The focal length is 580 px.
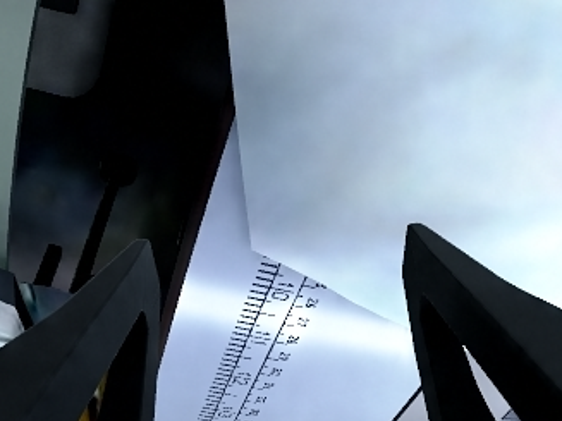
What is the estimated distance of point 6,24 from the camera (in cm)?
41.6

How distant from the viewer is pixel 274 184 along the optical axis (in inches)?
6.30

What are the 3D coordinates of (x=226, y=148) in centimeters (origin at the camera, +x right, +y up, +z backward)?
(-1.5, 1.7, -15.7)

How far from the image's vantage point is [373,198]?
0.536 feet

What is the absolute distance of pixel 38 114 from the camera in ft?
3.213

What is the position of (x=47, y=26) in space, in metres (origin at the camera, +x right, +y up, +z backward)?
(-0.306, 0.236, -0.690)

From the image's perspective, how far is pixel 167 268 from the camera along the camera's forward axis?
1.210 meters

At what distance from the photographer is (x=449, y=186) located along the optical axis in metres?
0.161

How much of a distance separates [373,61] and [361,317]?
9.6cm

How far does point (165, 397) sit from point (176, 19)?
773 millimetres

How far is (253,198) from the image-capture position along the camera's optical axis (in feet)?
0.534

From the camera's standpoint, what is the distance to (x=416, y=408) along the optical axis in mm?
236

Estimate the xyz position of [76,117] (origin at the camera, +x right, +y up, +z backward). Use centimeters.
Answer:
(-36.6, 16.3, -98.7)

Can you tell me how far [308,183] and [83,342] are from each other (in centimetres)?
9.6

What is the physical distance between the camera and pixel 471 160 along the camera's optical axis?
0.512 ft
